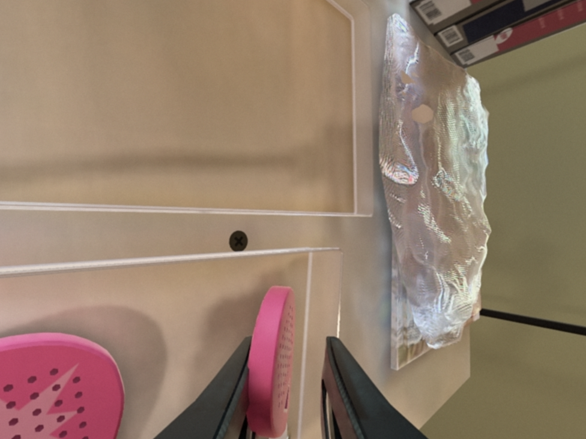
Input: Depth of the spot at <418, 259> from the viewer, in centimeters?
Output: Around 17.2 centimeters
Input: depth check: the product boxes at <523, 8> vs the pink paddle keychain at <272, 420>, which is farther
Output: The product boxes
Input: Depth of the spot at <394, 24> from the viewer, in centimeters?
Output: Around 18.1 centimeters
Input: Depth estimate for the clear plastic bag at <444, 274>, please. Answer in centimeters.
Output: Around 18.2 centimeters
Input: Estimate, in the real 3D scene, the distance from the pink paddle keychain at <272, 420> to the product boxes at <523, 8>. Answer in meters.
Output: Around 0.290 meters
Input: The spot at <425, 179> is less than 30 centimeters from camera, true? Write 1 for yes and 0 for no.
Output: 1
